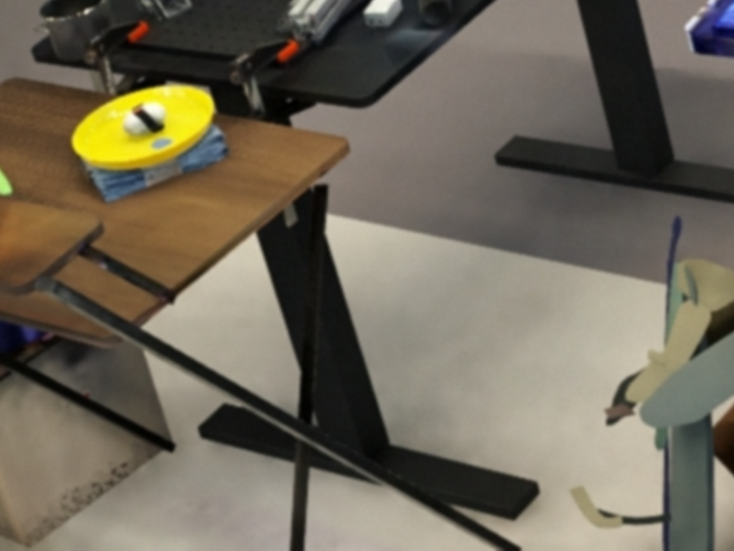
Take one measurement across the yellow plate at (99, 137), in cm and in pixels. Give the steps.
True size ≈ 18.1 cm
Edge pixels: (76, 151), (212, 105)
Size in the image = √((212 - 76)² + (151 - 105)²) = 144 px
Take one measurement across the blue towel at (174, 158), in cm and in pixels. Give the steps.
True size ≈ 17.9 cm
Edge pixels: (88, 178), (227, 147)
Size in the image = √((227 - 88)² + (178 - 147)²) = 142 px
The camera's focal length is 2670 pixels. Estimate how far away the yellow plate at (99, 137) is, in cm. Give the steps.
Depth = focal length · true size / size in the image = 2670 · 18.1 / 144 = 335.6 cm
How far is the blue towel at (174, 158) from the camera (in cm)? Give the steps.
Depth = focal length · true size / size in the image = 2670 · 17.9 / 142 = 336.6 cm
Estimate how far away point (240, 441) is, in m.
3.970
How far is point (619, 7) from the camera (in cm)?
421.2
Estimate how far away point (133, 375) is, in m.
3.977
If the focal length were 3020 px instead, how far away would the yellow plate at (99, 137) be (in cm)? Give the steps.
Depth = focal length · true size / size in the image = 3020 · 18.1 / 144 = 379.6 cm
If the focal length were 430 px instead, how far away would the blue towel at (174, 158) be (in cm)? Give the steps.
Depth = focal length · true size / size in the image = 430 · 17.9 / 142 = 54.2 cm
